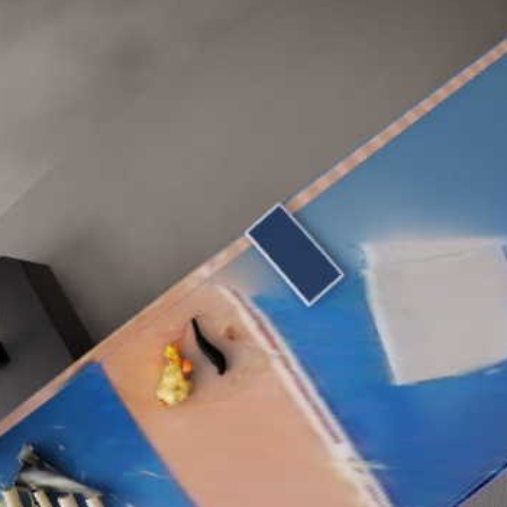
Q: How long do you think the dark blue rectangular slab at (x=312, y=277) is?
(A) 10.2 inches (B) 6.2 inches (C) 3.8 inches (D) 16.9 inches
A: (B) 6.2 inches
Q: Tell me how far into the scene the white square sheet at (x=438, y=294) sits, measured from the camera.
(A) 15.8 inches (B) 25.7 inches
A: (B) 25.7 inches
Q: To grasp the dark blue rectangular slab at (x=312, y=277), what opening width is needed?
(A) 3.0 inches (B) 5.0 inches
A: (A) 3.0 inches
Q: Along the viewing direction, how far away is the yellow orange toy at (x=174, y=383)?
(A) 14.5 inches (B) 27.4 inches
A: (B) 27.4 inches
